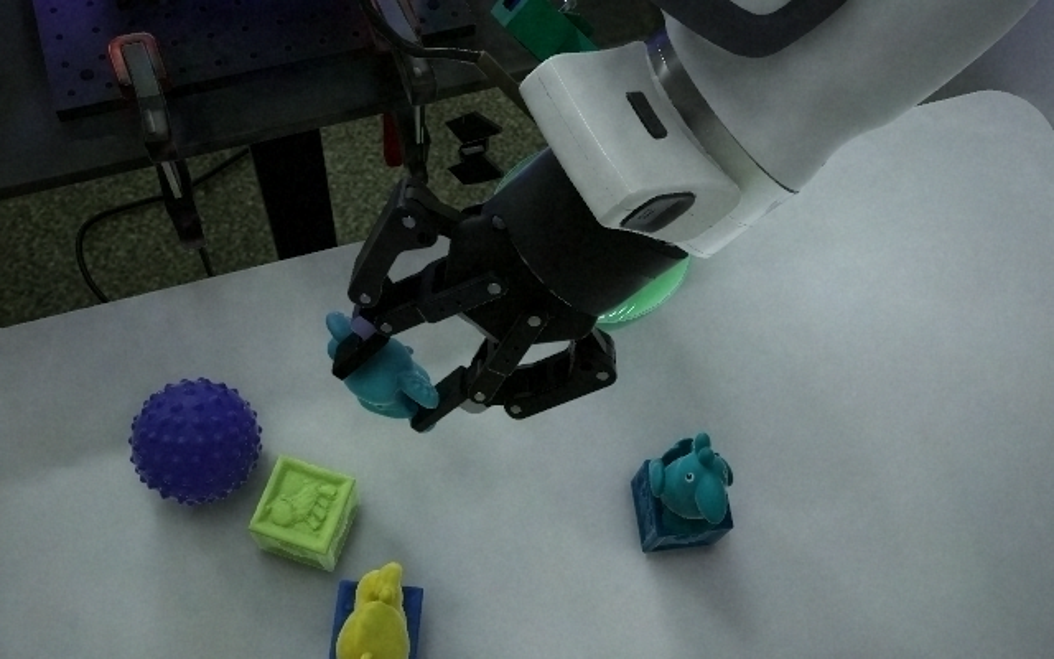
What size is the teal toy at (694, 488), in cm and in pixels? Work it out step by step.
Real span ≈ 6.3 cm
Edges: (678, 440), (708, 530)
Apparent span = √((708 - 678)² + (530 - 440)²) = 95 px
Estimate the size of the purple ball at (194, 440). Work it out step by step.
Real span ≈ 8.3 cm
Edges: (132, 425), (258, 457)
Apparent span = √((258 - 132)² + (457 - 425)²) = 130 px
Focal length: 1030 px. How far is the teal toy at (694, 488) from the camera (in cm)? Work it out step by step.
Distance = focal length · real span / apparent span = 1030 · 6.3 / 95 = 68.3 cm
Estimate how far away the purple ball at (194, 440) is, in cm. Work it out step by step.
Distance = focal length · real span / apparent span = 1030 · 8.3 / 130 = 65.8 cm
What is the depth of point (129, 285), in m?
1.472
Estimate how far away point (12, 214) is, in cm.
150.0
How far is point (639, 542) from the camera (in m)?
0.745
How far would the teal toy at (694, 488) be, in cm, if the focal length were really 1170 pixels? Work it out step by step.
Distance = focal length · real span / apparent span = 1170 · 6.3 / 95 = 77.6 cm
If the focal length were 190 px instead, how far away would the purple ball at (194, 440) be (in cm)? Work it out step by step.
Distance = focal length · real span / apparent span = 190 · 8.3 / 130 = 12.1 cm
